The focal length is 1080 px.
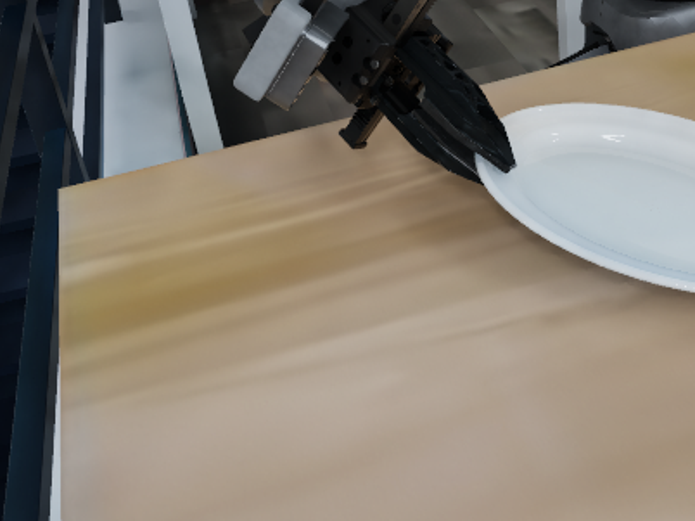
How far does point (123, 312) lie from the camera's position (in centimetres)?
51.6

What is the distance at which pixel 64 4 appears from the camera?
6.279 feet

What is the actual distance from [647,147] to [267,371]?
0.714 feet

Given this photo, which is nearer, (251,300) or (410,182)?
(251,300)

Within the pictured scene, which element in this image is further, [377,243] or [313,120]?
[313,120]

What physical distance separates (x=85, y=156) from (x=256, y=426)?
4.699 ft

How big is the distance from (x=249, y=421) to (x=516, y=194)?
0.157 meters

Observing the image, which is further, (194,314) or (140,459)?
(194,314)

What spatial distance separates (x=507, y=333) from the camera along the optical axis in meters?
0.457

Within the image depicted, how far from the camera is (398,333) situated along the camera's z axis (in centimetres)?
46.9

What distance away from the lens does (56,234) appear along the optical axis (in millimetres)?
1237

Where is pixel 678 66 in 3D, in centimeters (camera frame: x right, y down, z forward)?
(19.8, -11.6, 64.2)

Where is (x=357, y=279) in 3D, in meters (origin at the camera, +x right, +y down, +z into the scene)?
(0.004, 0.009, 0.508)

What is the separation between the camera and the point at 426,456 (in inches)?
15.91

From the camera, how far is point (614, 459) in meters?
0.388

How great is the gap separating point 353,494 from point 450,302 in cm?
11.8

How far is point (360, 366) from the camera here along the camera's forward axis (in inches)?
17.89
